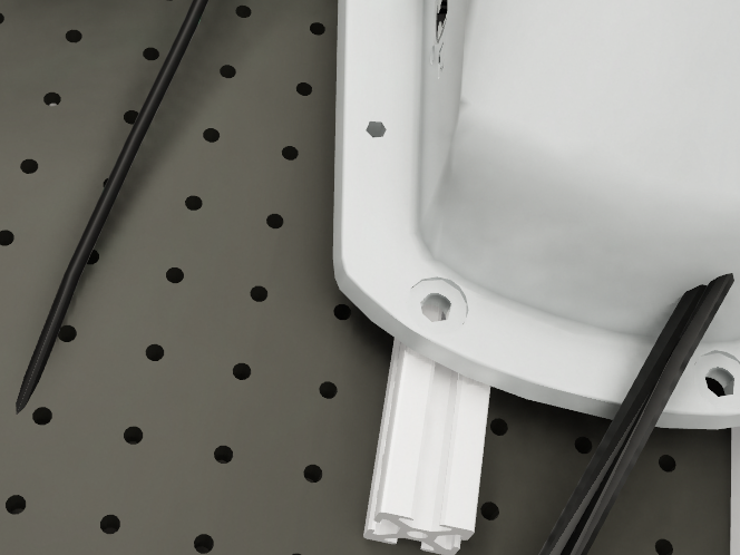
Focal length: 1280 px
Q1. i need the depth for the spot at (294, 479)
(in centimetres) Return JSON.
A1. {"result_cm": 36}

Q2. how far away is the spot at (728, 482) from the camera in this shot
(in centimetres) Return JSON.
A2. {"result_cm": 38}

Q3. Where along the depth axis is the spot at (497, 490), counting from the camera, in centimetres? Return JSON.
A3. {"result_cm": 37}

Q4. How far away from the viewer does the spot at (471, 217) sit, in centimetres? Return JSON.
A4. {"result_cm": 33}

